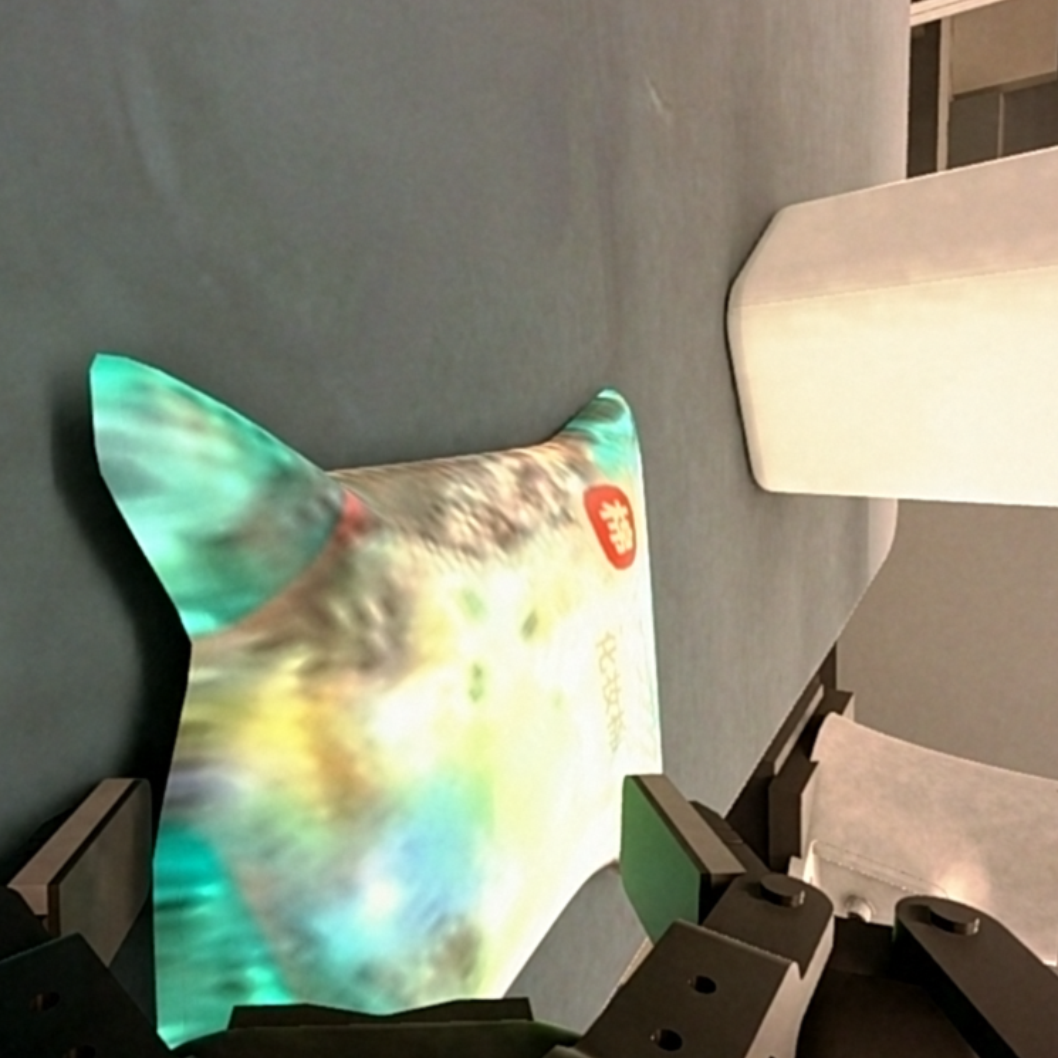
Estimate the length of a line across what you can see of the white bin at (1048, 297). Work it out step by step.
Real size ≈ 16.0 cm
Opposite edges: (948, 170), (948, 499)
Size in pixels = 499 − 170 = 329 px
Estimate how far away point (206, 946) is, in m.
0.125
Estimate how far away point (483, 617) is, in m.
0.170
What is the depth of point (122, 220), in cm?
13.6
